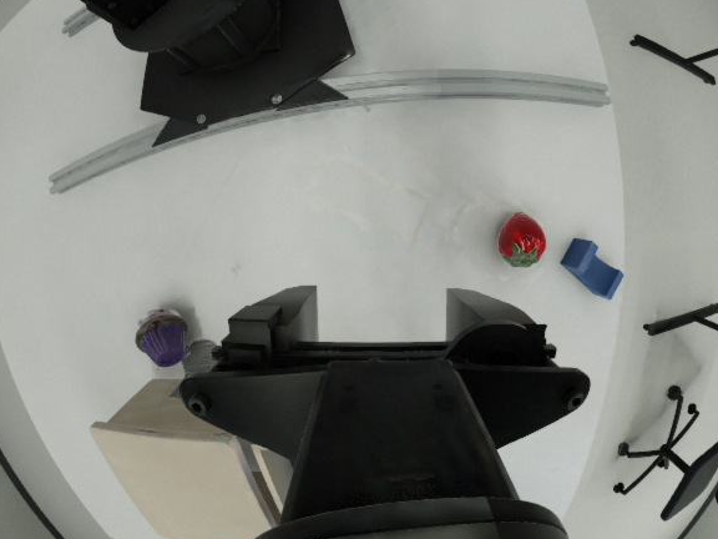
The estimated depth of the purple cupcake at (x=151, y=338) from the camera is 22.5 cm.
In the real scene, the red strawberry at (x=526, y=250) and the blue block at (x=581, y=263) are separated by 6.7 cm, point to point.
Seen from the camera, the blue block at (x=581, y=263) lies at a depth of 23.0 cm.
